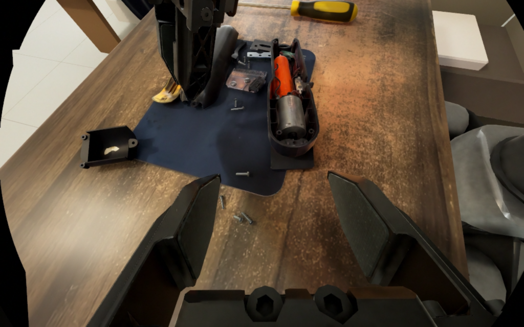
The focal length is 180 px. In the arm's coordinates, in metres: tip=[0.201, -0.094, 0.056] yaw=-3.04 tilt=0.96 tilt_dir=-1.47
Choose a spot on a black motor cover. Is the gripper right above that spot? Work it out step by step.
Black motor cover: at (108, 138)
Spot straight below the gripper: (271, 203)
Gap right in the picture ≈ -0.175 m
Gap up in the picture ≈ 0.073 m
Picture right, in the arm's axes = (cos(yaw), sin(yaw)) = (cos(-3.04), sin(-3.04)) = (-0.995, -0.101)
Picture up, in the arm's axes = (-sin(yaw), cos(yaw)) = (0.101, -0.995)
Move = gap right × picture right + gap up × picture up = -0.175 × (-0.995, -0.101) + 0.073 × (0.101, -0.995) = (0.181, -0.055) m
New position = tip + move = (0.201, -0.094) + (0.181, -0.055) = (0.382, -0.149) m
Length of the move = √(0.181² + (-0.055)²) = 0.189 m
Lined up (within 0.02 m)? 0.189 ≥ 0.02, so no
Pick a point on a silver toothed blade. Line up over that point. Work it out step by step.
Silver toothed blade: at (241, 75)
Spot straight below the gripper: (271, 203)
Gap right in the picture ≈ -0.033 m
Gap up in the picture ≈ 0.168 m
Picture right, in the arm's axes = (cos(yaw), sin(yaw)) = (cos(-3.04), sin(-3.04)) = (-0.995, -0.101)
Picture up, in the arm's axes = (-sin(yaw), cos(yaw)) = (0.101, -0.995)
Move = gap right × picture right + gap up × picture up = -0.033 × (-0.995, -0.101) + 0.168 × (0.101, -0.995) = (0.050, -0.164) m
New position = tip + move = (0.201, -0.094) + (0.050, -0.164) = (0.251, -0.258) m
Length of the move = √(0.050² + (-0.164)²) = 0.171 m
Lined up before moving (within 0.02 m)? 0.171 ≥ 0.02, so no
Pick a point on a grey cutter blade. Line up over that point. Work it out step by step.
Grey cutter blade: at (265, 43)
Spot straight below the gripper: (271, 203)
Gap right in the picture ≈ -0.001 m
Gap up in the picture ≈ 0.231 m
Picture right, in the arm's axes = (cos(yaw), sin(yaw)) = (cos(-3.04), sin(-3.04)) = (-0.995, -0.101)
Picture up, in the arm's axes = (-sin(yaw), cos(yaw)) = (0.101, -0.995)
Move = gap right × picture right + gap up × picture up = -0.001 × (-0.995, -0.101) + 0.231 × (0.101, -0.995) = (0.024, -0.230) m
New position = tip + move = (0.201, -0.094) + (0.024, -0.230) = (0.225, -0.324) m
Length of the move = √(0.024² + (-0.230)²) = 0.231 m
Lined up before moving (within 0.02 m)? 0.231 ≥ 0.02, so no
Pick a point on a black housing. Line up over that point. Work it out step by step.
Black housing: at (290, 142)
Spot straight below the gripper: (271, 203)
Gap right in the picture ≈ 0.018 m
Gap up in the picture ≈ 0.048 m
Picture right, in the arm's axes = (cos(yaw), sin(yaw)) = (cos(-3.04), sin(-3.04)) = (-0.995, -0.101)
Picture up, in the arm's axes = (-sin(yaw), cos(yaw)) = (0.101, -0.995)
Move = gap right × picture right + gap up × picture up = 0.018 × (-0.995, -0.101) + 0.048 × (0.101, -0.995) = (-0.013, -0.050) m
New position = tip + move = (0.201, -0.094) + (-0.013, -0.050) = (0.188, -0.144) m
Length of the move = √((-0.013)² + (-0.050)²) = 0.052 m
Lined up before moving (within 0.02 m)? 0.052 ≥ 0.02, so no
